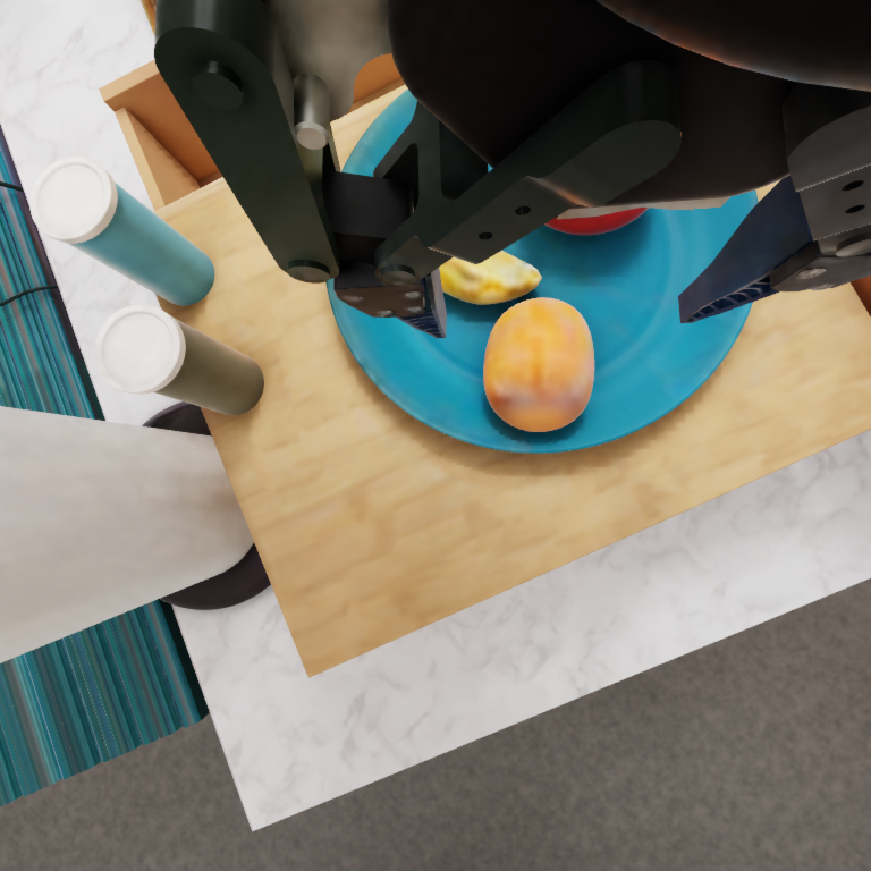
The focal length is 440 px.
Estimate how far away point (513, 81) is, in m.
0.054
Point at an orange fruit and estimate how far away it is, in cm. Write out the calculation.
Pixel: (517, 363)
Edge pixels: (538, 298), (538, 432)
Apparent size = 432 − 298 = 134 px
Real size ≈ 7.1 cm
Depth = focal length × real size / apparent size = 440 × 7.1 / 134 = 23.3 cm
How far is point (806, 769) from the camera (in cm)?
112.9
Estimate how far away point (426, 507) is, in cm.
27.2
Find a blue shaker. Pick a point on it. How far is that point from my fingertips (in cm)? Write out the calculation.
Where the fingertips would meet: pixel (554, 326), depth ≈ 18.3 cm
Blue shaker: pixel (150, 254), depth ≈ 24.4 cm
Forward = object depth − fingertip depth = 24.4 − 18.3 = 6.1 cm
Right of the fingertips ≈ -20.9 cm
Down from the fingertips ≈ -5.6 cm
Total distance = √(forward² + right² + down²) = √(6.1² + (-20.9)² + (-5.6)²) = 22.5 cm
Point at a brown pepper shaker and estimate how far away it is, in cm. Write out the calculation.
Pixel: (221, 369)
Edge pixels: (202, 407), (222, 342)
Apparent size = √((222 − 202)² + (407 − 342)²) = 68 px
Real size ≈ 3.9 cm
Depth = focal length × real size / apparent size = 440 × 3.9 / 68 = 25.2 cm
